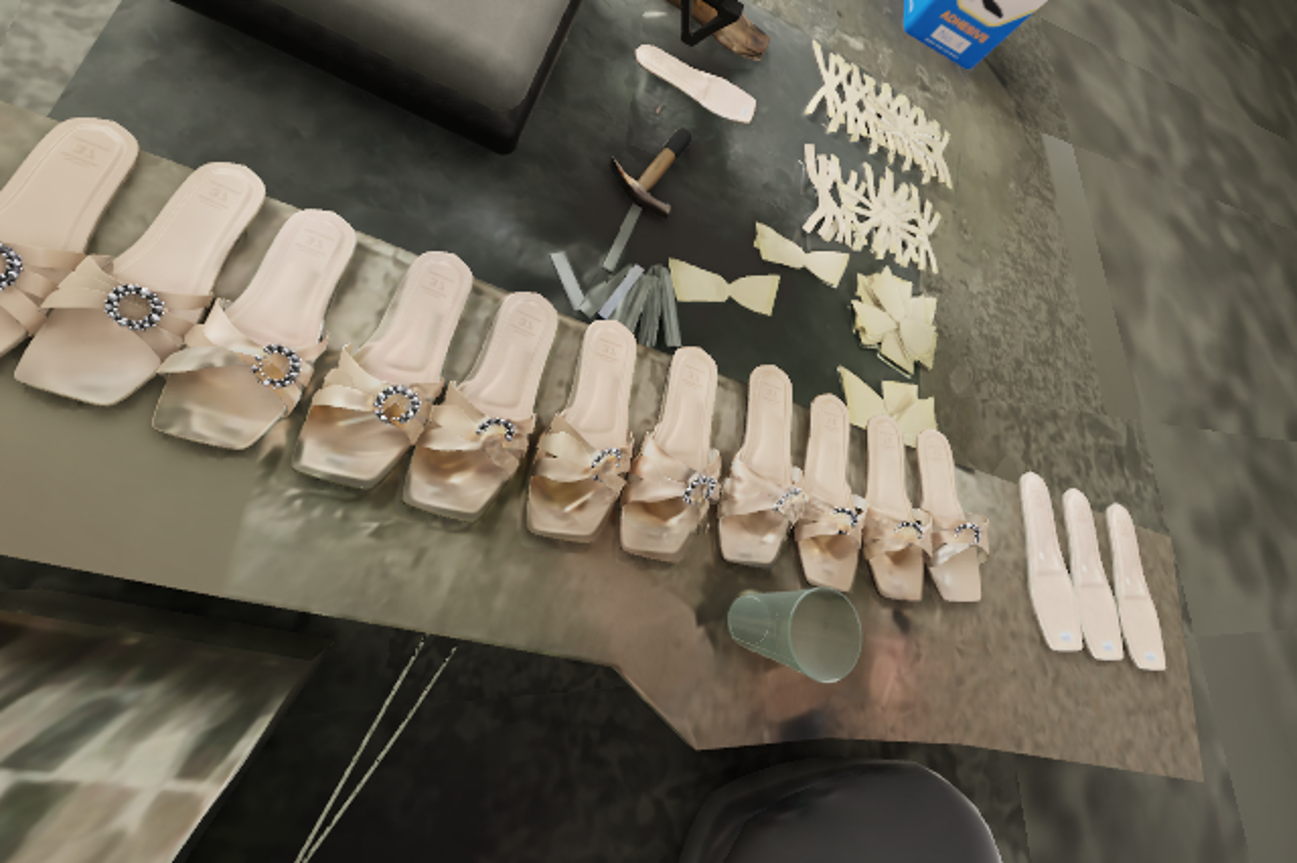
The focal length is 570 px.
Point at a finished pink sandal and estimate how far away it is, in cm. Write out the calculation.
Pixel: (475, 454)
Opposite edges: (437, 514), (544, 300)
Apparent size = sqrt((544 - 437)^2 + (514 - 300)^2) = 239 px
Actual size ≈ 25.1 cm
Distance from the camera = focal length * actual size / apparent size = 570 * 25.1 / 239 = 59.9 cm
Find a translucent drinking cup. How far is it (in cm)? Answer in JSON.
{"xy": [819, 614], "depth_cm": 57.4}
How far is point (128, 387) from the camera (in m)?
0.474
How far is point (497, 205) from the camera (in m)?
0.865
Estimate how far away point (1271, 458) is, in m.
1.521
